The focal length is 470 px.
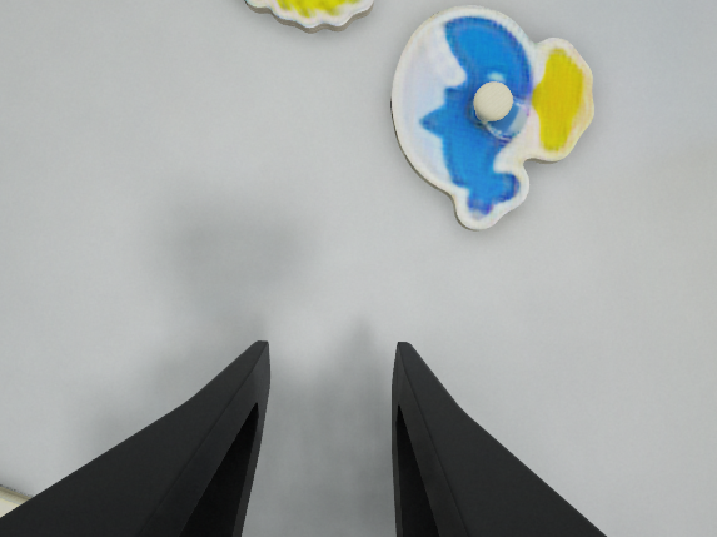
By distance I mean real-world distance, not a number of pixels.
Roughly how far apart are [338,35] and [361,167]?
0.046m

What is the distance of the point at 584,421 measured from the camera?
0.158 meters

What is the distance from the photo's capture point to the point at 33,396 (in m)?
0.158

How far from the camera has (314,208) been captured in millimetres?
161

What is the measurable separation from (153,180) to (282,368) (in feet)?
0.255

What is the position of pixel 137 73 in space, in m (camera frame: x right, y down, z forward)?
(-0.077, -0.067, 0.163)

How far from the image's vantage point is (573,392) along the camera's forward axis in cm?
15.8

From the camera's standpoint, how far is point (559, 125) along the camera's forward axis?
15.8 centimetres

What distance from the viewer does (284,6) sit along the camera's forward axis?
0.160 m

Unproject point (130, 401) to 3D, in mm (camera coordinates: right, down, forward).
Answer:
(-77, 45, 158)

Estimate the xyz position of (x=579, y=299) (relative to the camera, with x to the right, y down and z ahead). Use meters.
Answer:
(0.074, 0.011, 0.159)

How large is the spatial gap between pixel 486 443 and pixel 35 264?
16.0 centimetres

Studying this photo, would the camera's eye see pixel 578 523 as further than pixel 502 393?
No

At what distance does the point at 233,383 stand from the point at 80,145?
12.1cm

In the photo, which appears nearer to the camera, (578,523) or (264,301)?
(578,523)

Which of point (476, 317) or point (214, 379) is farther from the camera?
point (476, 317)

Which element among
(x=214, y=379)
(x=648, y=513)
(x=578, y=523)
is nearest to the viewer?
(x=578, y=523)

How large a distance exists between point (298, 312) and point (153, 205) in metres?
0.062

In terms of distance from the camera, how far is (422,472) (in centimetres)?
7.6

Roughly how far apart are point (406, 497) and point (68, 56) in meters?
0.176

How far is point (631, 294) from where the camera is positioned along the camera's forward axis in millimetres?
160

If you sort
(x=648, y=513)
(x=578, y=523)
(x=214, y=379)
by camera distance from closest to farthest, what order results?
(x=578, y=523) < (x=214, y=379) < (x=648, y=513)

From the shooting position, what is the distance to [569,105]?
0.159 meters
